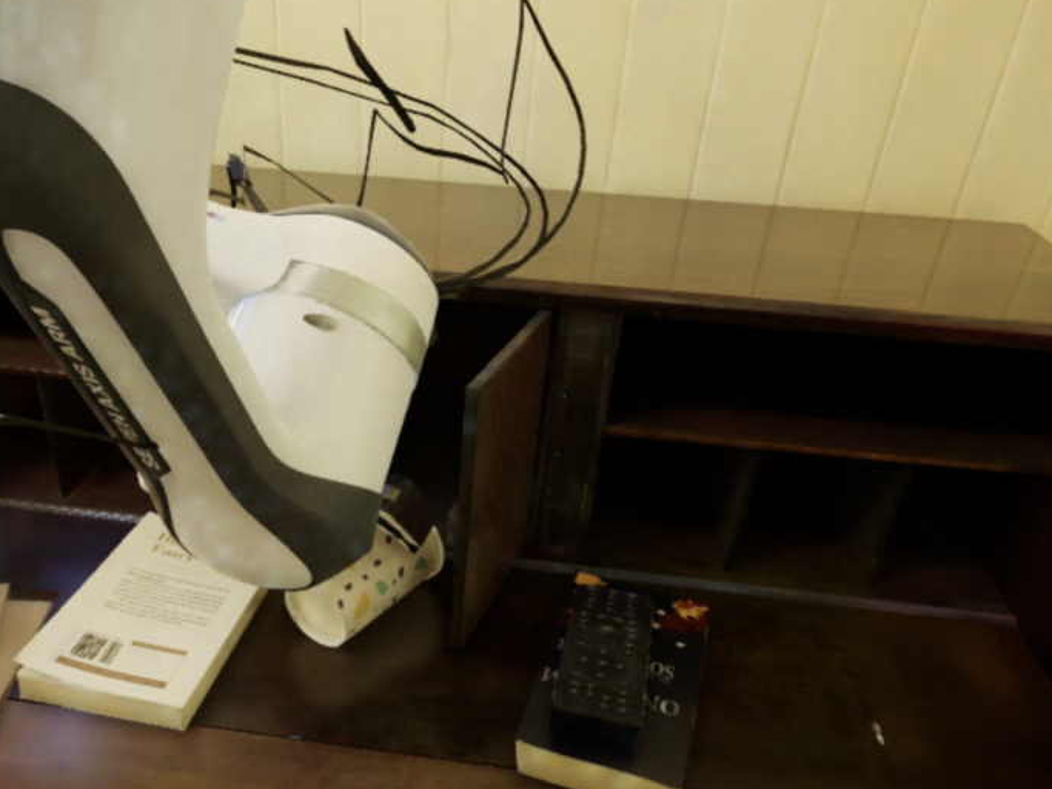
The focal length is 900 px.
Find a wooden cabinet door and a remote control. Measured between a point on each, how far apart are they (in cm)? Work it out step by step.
Wooden cabinet door: at (498, 466), depth ~ 65.2 cm
Remote control: at (593, 689), depth ~ 59.1 cm
Difference across the image ~ 16.0 cm
Depth difference = 65.2 - 59.1 = 6.1 cm
Total distance = sqrt(difference across the image**2 + depth difference**2) = sqrt(16.0**2 + 6.1**2) = 17.1 cm
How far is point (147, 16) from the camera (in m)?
0.225
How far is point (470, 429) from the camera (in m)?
0.582
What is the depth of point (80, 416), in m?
0.855
